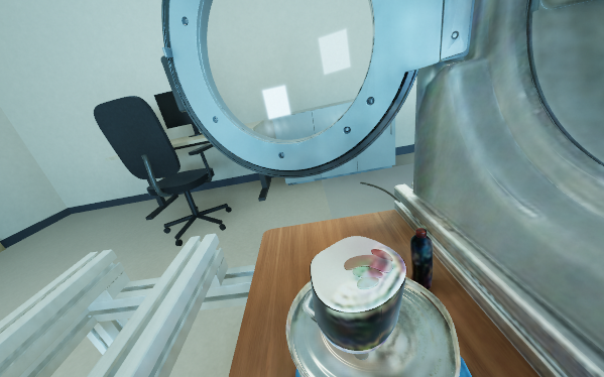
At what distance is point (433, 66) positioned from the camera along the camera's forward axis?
230mm

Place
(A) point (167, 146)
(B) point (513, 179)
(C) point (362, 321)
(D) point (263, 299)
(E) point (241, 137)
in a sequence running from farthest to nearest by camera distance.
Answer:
1. (A) point (167, 146)
2. (E) point (241, 137)
3. (D) point (263, 299)
4. (B) point (513, 179)
5. (C) point (362, 321)

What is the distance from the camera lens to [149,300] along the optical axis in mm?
196

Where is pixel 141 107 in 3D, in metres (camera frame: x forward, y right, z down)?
(1.429, -1.016, -0.490)

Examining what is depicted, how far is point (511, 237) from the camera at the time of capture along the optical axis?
6.43 inches

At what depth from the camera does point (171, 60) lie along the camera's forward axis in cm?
25.2

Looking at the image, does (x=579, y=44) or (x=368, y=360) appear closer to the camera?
(x=368, y=360)

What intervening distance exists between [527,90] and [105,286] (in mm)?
472

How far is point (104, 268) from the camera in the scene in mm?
283

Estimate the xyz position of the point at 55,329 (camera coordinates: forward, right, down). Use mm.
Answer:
(214, -262, 150)

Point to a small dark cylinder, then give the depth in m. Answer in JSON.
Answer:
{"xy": [426, 249], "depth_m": 0.197}

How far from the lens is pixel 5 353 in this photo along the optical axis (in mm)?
174

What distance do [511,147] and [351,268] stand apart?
0.175 meters

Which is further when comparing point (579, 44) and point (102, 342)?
point (102, 342)

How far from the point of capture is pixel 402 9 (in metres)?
0.200

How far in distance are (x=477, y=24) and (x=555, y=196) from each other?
0.462ft

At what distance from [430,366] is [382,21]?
23.1 centimetres

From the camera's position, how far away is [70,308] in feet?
0.764
